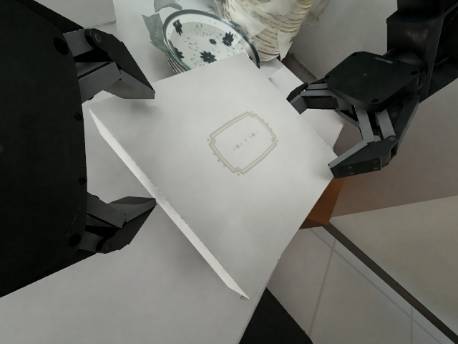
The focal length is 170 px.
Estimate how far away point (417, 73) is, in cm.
15.0
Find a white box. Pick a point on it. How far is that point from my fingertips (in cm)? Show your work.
Where the fingertips would meet: at (147, 149), depth ≈ 15.6 cm
White box: at (231, 120), depth ≈ 18.2 cm
Forward = object depth - fingertip depth = 18.2 - 15.6 = 2.6 cm
Right of the fingertips ≈ 7.5 cm
Down from the fingertips ≈ -3.4 cm
Distance = √(forward² + right² + down²) = √(2.6² + 7.5² + (-3.4)²) = 8.6 cm
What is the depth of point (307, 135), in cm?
21.7
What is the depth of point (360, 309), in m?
1.161
